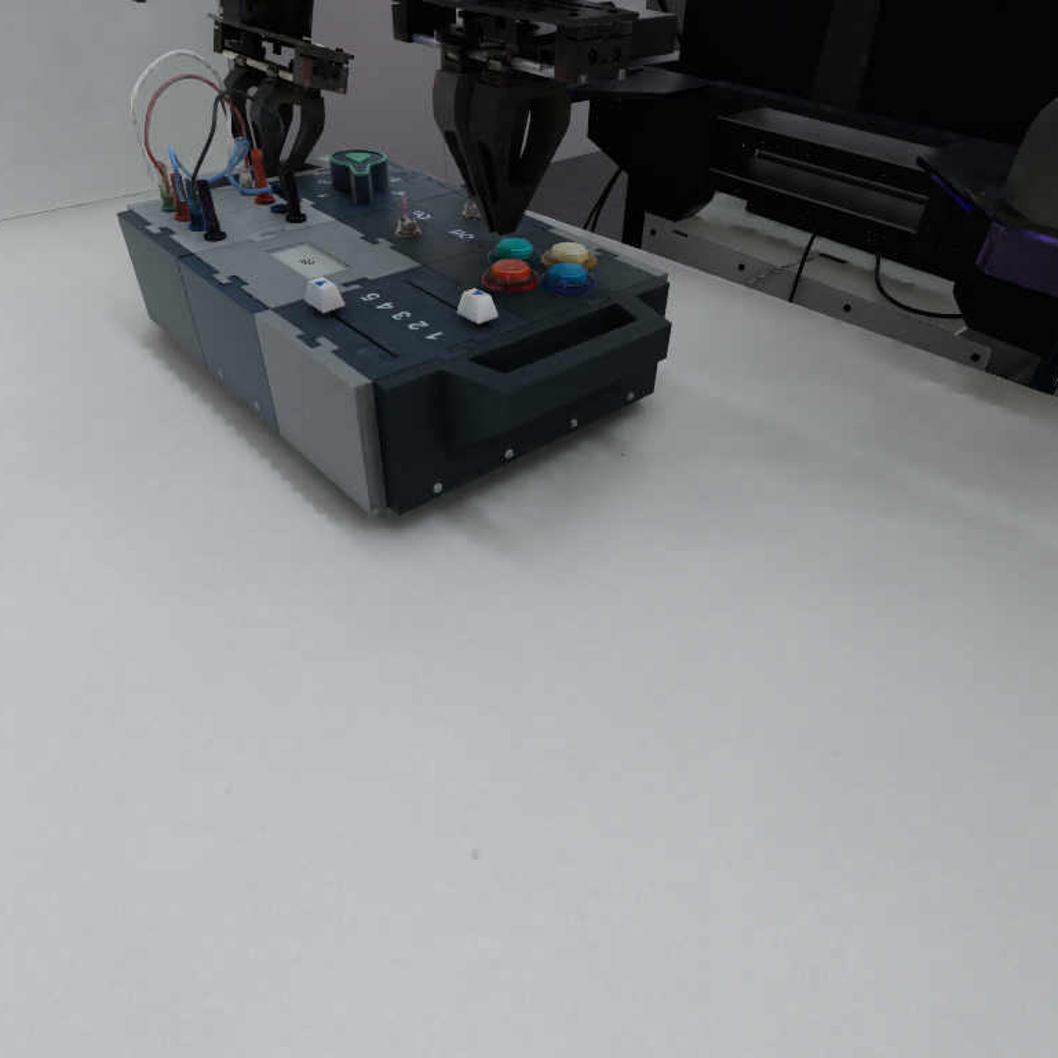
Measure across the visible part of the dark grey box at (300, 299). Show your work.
Actual size ≈ 33.8 cm
Endpoints: (118, 222), (589, 423)
Size in pixels = √((589 - 118)² + (423 - 222)²) = 512 px
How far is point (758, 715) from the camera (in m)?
0.33
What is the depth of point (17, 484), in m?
0.43
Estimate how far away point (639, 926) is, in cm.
25.9
